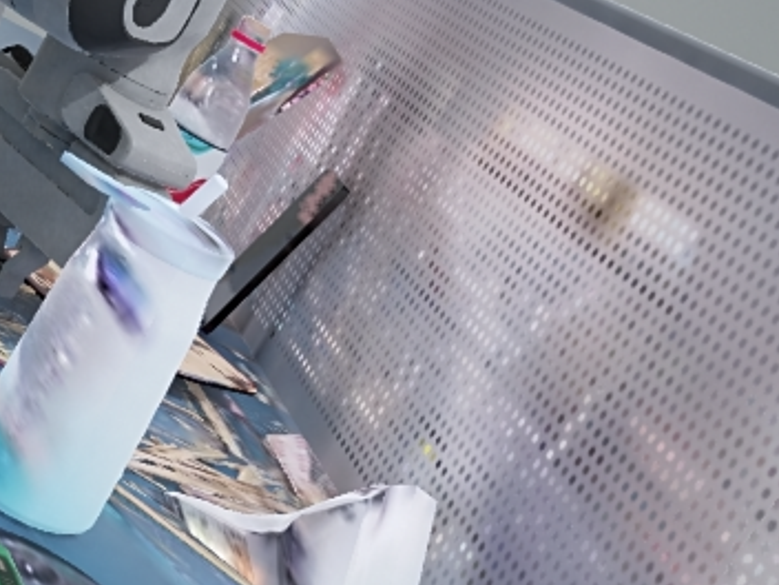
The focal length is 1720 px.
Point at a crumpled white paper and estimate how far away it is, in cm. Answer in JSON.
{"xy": [297, 559], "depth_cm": 94.9}
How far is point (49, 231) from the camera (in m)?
1.081
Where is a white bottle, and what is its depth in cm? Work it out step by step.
Location: (82, 349)
Opposite edges: (8, 514), (156, 257)
Size in pixels = √((156 - 8)² + (514 - 257)²) = 297 px
True size ≈ 14.7 cm
Distance from the camera = focal length × true size / size in pixels = 1720 × 14.7 / 297 = 85.1 cm
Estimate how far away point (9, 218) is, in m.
1.110
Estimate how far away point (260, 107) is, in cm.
153.0
